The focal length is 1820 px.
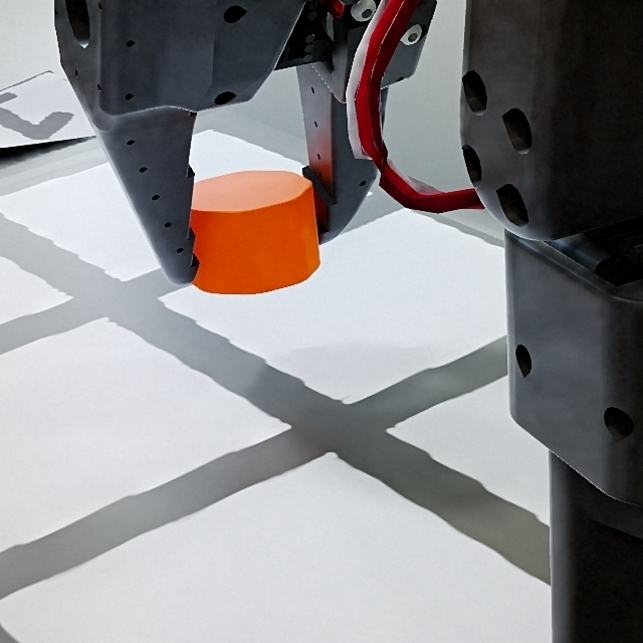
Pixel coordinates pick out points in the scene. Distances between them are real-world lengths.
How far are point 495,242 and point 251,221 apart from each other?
0.373 ft

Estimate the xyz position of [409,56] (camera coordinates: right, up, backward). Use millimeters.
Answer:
(18, 54, -369)

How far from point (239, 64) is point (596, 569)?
13.7 cm

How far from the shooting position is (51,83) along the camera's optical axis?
64.1cm

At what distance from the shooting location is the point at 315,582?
35.6 centimetres

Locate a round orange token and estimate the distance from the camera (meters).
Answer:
(255, 210), 0.403 meters

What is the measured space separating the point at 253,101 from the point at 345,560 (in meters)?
0.288

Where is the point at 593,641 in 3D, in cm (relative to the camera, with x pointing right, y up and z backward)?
(3.9, -4.5, -25.9)

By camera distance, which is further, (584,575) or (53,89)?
(53,89)

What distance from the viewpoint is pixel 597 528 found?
0.821 ft

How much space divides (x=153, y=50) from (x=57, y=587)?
10.7cm

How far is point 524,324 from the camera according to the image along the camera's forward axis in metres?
0.235

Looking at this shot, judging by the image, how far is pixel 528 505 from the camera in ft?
1.232

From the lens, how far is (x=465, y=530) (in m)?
0.369

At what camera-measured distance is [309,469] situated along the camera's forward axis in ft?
1.294

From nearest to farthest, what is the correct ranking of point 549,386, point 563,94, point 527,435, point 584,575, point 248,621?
1. point 563,94
2. point 549,386
3. point 584,575
4. point 248,621
5. point 527,435

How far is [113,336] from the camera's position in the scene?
0.461 m

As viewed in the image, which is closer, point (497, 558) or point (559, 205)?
point (559, 205)
